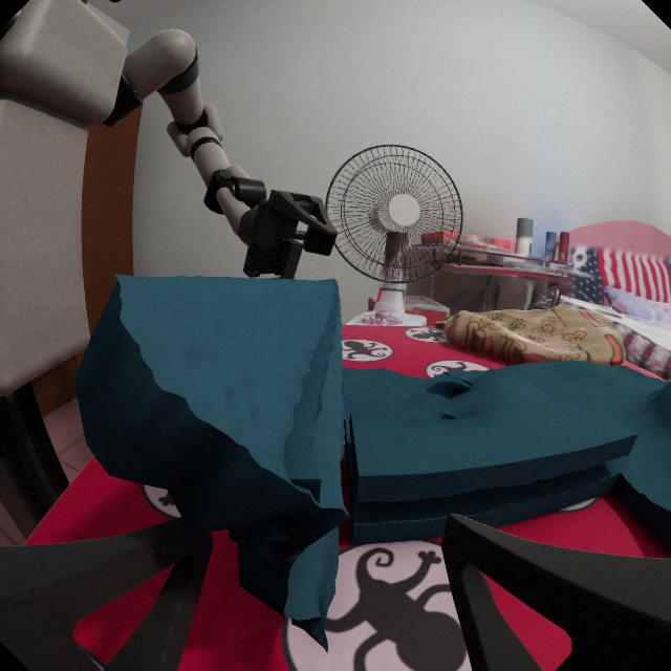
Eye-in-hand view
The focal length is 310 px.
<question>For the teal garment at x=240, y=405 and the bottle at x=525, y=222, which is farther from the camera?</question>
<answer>The bottle is farther.</answer>
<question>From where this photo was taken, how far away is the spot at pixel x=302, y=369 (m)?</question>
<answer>It's about 0.084 m away.</answer>
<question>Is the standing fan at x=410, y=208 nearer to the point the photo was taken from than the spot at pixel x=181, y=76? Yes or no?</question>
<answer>no</answer>
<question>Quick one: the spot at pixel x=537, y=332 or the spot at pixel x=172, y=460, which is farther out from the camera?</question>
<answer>The farther one is the spot at pixel x=537, y=332.</answer>
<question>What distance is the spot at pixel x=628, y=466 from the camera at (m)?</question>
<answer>Maybe 0.171 m.</answer>
